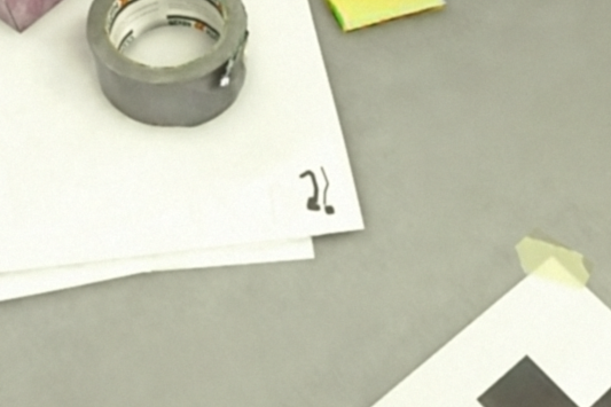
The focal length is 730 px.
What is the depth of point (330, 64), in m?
0.513
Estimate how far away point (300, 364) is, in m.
0.411
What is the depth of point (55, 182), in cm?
46.2
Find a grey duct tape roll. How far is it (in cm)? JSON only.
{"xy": [226, 67], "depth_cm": 44.5}
